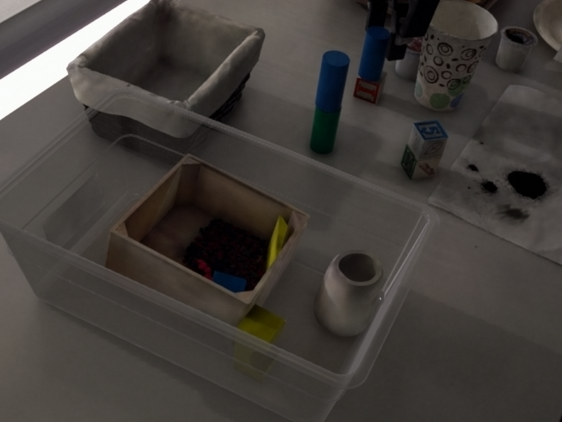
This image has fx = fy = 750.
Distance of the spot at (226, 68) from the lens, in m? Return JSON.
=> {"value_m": 0.802}
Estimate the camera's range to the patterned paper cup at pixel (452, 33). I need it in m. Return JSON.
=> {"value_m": 0.930}
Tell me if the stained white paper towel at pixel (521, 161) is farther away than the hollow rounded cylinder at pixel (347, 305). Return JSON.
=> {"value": true}
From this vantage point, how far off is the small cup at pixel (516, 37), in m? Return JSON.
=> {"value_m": 1.019}
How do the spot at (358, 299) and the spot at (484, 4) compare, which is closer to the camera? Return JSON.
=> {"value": "spot at (358, 299)"}
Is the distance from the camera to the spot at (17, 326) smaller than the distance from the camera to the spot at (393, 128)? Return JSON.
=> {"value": true}
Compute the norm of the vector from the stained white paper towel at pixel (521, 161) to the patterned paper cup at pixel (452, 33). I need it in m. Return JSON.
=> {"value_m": 0.185}
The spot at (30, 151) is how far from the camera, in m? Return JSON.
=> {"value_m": 0.810}
